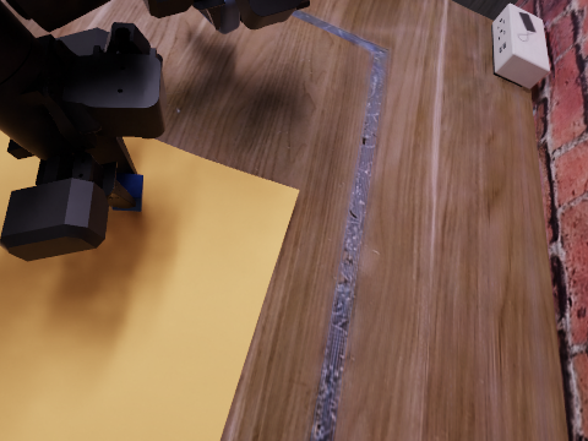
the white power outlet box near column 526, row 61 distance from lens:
26.4 in
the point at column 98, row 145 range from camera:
14.1 in
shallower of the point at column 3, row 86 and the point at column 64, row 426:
The point at column 3, row 86
